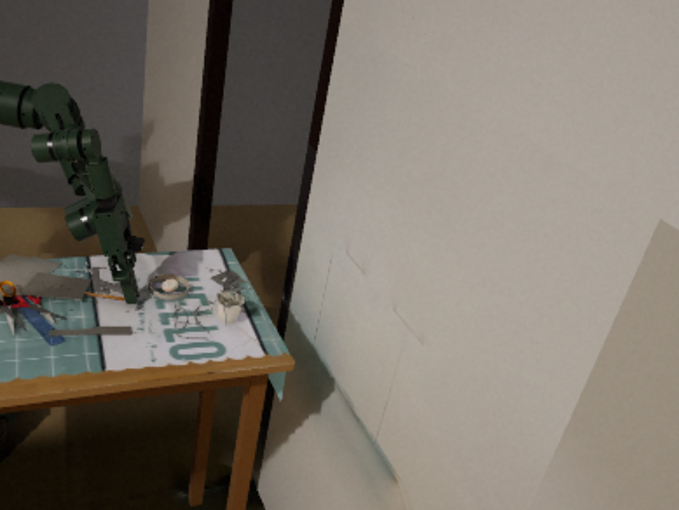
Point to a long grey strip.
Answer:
[116, 330]

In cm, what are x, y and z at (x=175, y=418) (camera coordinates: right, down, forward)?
(-55.7, 55.2, 235.8)

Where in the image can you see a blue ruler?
(42,329)

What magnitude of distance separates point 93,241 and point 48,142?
6.680 ft

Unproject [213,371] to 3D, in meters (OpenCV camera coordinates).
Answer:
(-0.245, 0.226, 1.356)

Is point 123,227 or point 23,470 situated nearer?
point 123,227

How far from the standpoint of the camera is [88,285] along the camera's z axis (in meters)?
1.509

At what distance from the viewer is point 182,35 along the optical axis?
2.626 m

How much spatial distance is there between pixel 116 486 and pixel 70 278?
2.775 feet

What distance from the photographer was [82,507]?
6.525 ft

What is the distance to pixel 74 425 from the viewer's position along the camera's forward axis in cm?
224.6

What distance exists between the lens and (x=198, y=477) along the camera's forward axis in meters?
2.012

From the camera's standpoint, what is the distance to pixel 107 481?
82.02 inches

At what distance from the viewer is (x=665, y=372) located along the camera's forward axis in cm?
82.1

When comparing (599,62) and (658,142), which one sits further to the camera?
(599,62)

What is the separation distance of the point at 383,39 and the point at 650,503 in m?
0.900

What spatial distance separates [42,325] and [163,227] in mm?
1779

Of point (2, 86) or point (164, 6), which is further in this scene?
point (164, 6)

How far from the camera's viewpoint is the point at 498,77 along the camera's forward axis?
104.4 centimetres
